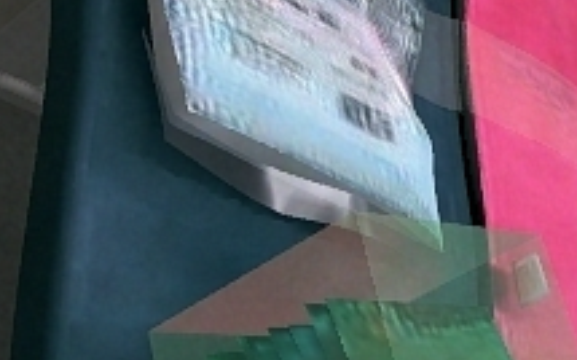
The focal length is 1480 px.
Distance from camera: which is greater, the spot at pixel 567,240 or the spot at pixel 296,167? spot at pixel 567,240
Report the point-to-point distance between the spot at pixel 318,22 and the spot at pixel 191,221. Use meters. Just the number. 0.112
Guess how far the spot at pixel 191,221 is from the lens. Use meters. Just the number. 0.512
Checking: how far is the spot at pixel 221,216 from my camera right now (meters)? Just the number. 0.523
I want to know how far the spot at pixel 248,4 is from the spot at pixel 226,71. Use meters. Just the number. 0.043
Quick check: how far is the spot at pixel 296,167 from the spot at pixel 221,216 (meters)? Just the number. 0.032
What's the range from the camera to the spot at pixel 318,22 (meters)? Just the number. 0.580
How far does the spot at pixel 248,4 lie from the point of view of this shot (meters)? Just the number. 0.548
